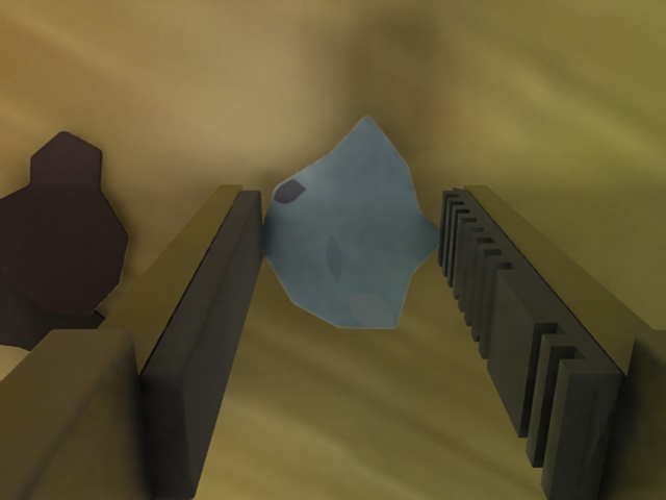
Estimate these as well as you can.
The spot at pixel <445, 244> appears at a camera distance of nine centimetres.
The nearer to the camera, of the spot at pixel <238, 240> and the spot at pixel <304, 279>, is the spot at pixel <238, 240>.
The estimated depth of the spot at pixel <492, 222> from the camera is eight centimetres.
